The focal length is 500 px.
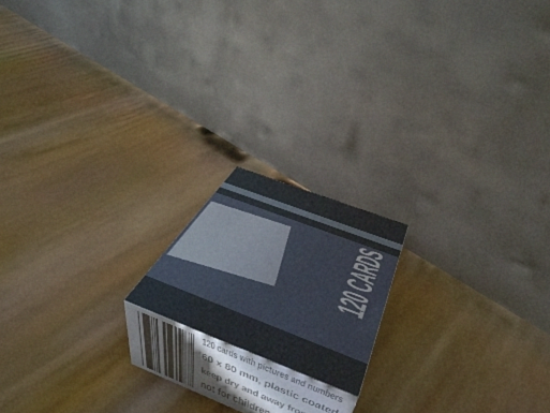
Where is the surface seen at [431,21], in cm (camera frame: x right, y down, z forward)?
(6.1, -7.2, 19.1)

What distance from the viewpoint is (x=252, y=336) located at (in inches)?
6.13

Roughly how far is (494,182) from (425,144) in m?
0.03

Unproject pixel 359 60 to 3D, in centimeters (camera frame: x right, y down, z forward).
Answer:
(3.8, -6.5, 22.0)

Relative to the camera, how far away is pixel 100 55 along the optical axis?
355mm

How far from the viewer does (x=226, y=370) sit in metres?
0.16

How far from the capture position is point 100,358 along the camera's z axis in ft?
0.61

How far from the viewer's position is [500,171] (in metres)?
0.20

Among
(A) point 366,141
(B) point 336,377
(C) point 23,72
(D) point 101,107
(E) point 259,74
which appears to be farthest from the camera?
(C) point 23,72

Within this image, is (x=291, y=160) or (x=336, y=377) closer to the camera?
(x=336, y=377)

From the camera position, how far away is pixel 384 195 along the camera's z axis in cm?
24.4

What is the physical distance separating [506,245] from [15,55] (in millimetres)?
329

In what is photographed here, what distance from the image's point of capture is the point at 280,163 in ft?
0.93

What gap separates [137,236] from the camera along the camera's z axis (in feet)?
0.76

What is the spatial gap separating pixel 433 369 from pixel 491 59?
0.397 feet

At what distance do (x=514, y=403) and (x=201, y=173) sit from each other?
0.18 m

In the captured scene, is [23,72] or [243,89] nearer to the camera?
[243,89]

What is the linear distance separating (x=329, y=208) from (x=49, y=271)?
0.12 m

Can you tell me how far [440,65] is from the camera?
19.7 cm

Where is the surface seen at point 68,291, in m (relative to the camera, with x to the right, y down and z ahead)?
(-0.082, 0.034, 0.206)

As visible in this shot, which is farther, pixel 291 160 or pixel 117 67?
pixel 117 67

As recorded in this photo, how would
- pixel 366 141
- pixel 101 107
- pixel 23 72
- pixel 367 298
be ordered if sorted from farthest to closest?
pixel 23 72 → pixel 101 107 → pixel 366 141 → pixel 367 298

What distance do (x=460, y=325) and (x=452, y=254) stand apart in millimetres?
35
